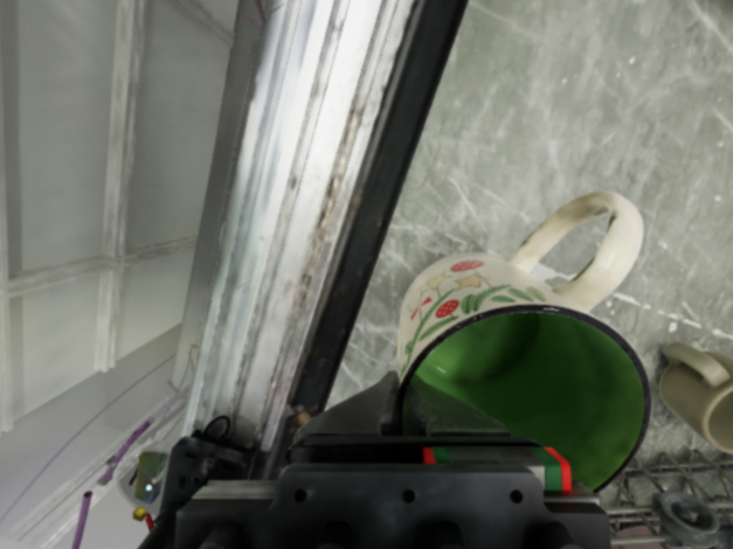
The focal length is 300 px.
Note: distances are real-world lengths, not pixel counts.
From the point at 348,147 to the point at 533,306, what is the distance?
18.9 centimetres

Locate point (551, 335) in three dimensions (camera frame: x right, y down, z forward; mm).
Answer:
(121, 40, 185)

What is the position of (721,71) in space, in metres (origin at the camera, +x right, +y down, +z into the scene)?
(0.240, -0.137, 0.187)

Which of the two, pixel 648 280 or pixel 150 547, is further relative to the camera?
pixel 150 547

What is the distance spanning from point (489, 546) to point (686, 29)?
0.312 metres

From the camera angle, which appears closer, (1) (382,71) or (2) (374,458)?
(2) (374,458)

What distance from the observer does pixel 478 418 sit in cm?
8.0

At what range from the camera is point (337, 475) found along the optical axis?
5.6cm

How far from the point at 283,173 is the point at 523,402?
235mm

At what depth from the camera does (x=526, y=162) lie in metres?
0.217

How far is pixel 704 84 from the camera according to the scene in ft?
0.624

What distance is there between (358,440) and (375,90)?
0.225 m

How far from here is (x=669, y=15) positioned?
0.606 ft

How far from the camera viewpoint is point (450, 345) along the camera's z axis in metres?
0.220

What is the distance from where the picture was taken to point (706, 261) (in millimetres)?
215

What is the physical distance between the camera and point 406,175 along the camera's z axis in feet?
0.792
